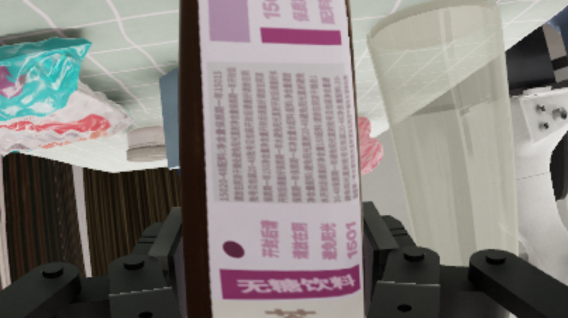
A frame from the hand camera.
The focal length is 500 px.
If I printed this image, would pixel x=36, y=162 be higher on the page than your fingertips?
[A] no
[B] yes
B
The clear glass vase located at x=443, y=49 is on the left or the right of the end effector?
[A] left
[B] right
B
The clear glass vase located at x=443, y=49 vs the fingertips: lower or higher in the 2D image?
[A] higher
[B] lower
A
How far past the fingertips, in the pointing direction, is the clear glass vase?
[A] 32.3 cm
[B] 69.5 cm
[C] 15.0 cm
C
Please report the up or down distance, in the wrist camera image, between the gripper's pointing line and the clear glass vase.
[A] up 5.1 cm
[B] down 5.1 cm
A
